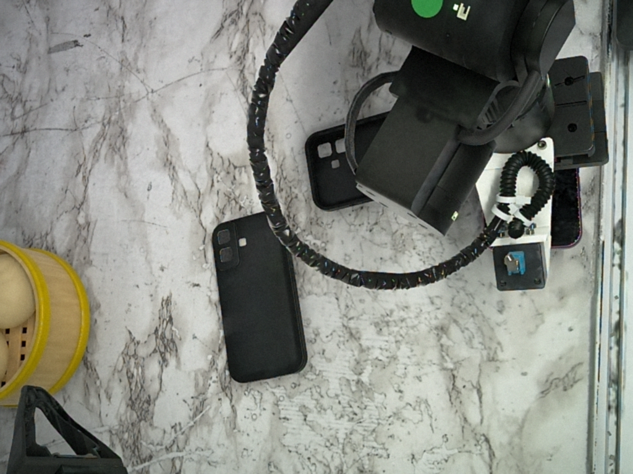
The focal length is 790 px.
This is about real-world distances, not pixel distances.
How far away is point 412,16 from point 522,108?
0.069m

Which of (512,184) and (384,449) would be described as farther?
(384,449)

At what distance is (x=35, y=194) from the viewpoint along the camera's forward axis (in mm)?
837

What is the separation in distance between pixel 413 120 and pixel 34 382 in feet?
1.644

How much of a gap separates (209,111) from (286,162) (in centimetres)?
10.3

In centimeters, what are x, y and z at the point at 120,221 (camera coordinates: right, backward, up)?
(-19.6, -79.0, 1.6)

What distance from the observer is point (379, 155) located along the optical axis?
405 mm

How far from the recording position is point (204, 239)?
29.52 inches

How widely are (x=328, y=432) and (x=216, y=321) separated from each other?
14.8cm

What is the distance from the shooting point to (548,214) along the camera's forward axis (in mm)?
502

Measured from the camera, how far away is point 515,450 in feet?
2.006

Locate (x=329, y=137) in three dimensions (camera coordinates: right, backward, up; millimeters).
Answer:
(12, -717, 91)

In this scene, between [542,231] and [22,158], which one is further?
[22,158]

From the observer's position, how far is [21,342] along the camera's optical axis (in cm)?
77.4

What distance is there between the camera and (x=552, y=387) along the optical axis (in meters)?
0.610

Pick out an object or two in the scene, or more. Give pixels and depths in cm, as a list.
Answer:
- black phone case [254,305]: 70.6 cm

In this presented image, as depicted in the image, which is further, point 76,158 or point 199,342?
point 76,158

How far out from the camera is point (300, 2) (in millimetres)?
363
